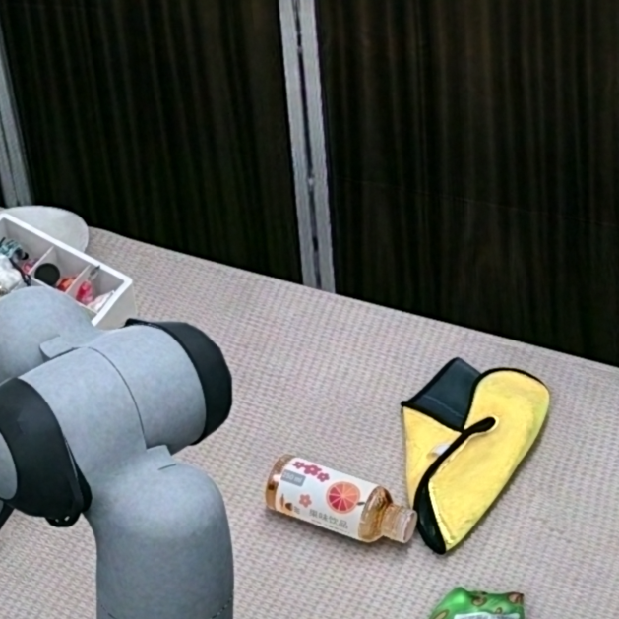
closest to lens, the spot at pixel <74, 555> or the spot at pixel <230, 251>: the spot at pixel <74, 555>
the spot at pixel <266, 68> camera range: 8.8 ft
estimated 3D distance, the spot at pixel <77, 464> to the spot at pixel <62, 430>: 0.1 ft
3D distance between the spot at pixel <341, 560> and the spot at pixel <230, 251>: 3.3 ft
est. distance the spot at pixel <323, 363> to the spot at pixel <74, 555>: 1.4 ft
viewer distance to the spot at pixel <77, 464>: 4.5 ft
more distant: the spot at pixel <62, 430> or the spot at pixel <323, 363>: the spot at pixel <323, 363>
